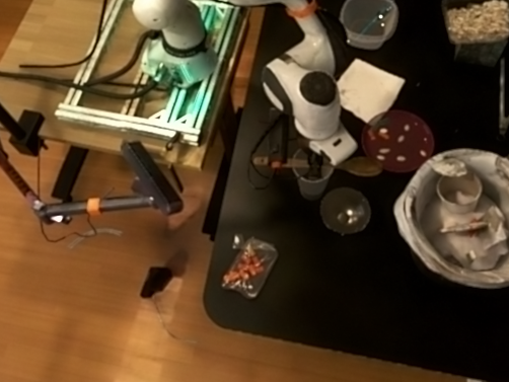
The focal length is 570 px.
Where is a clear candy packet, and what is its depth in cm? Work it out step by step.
Location: (242, 273)
Endpoints: (239, 291), (258, 240)
Apparent size = sqrt((258 - 239)^2 + (291 - 240)^2) = 54 px
Physical size: about 13.6 cm
Depth = focal length * physical size / apparent size = 570 * 13.6 / 54 = 143.6 cm
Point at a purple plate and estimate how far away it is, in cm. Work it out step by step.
Location: (417, 138)
Endpoints: (361, 141), (433, 141)
Apparent size = 433 - 361 = 72 px
Physical size: about 18.8 cm
Depth = focal length * physical size / apparent size = 570 * 18.8 / 72 = 148.8 cm
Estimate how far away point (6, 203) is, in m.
2.414
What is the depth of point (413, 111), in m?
1.597
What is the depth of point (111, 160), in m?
2.449
